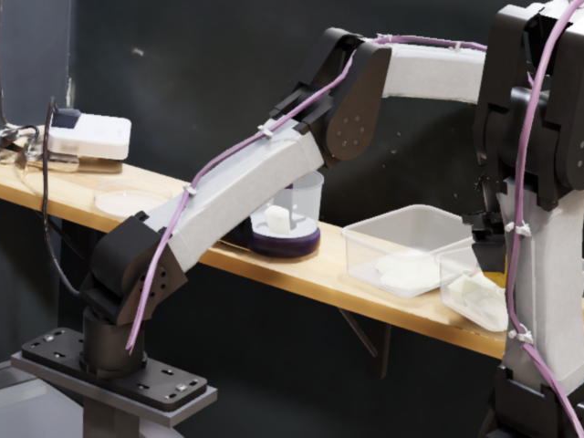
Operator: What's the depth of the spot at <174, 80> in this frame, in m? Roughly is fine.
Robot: The camera is 2.2 meters from the spot at <174, 80>.
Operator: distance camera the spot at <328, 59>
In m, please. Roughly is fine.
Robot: I'd estimate 1.6 meters.
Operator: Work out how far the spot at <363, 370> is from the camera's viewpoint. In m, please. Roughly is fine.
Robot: Around 2.1 meters.
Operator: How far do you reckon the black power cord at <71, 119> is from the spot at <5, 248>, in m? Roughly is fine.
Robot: Best guess: 0.3 meters.
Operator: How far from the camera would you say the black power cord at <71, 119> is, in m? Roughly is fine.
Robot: The black power cord at <71, 119> sits about 2.2 meters away.
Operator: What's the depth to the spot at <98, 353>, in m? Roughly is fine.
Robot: 1.5 meters or so.
